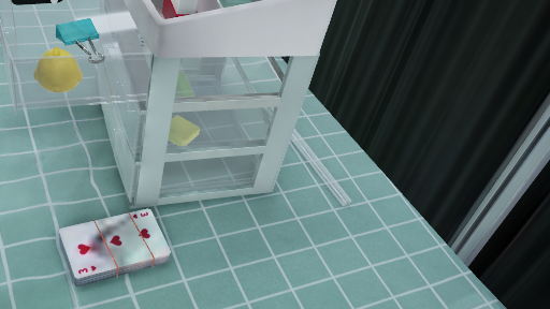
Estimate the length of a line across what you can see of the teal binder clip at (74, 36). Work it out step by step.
Real size ~ 3.7 cm
Endpoints: (55, 36), (98, 36)
Size in the image = 98 - 55 = 43 px
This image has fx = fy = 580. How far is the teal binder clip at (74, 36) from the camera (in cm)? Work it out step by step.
Distance = focal length * real size / size in the image = 580 * 3.7 / 43 = 49.9 cm
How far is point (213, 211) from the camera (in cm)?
58.8
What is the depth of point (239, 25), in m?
0.454
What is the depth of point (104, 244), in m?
0.513
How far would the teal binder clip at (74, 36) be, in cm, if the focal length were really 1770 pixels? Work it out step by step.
Distance = focal length * real size / size in the image = 1770 * 3.7 / 43 = 152.3 cm
